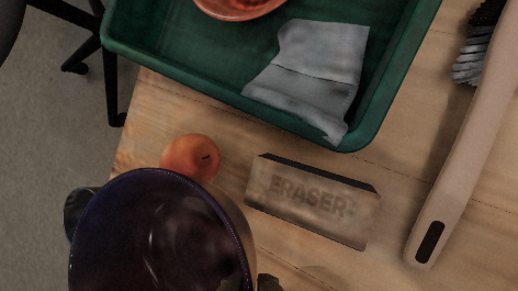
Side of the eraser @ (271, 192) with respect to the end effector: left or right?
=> Right, no doubt.
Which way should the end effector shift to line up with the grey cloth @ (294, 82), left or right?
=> Right for the grey cloth @ (294, 82).
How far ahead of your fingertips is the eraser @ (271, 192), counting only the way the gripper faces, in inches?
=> Approx. 3.7 in.
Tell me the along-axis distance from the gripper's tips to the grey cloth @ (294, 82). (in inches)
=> 3.9 in ahead.
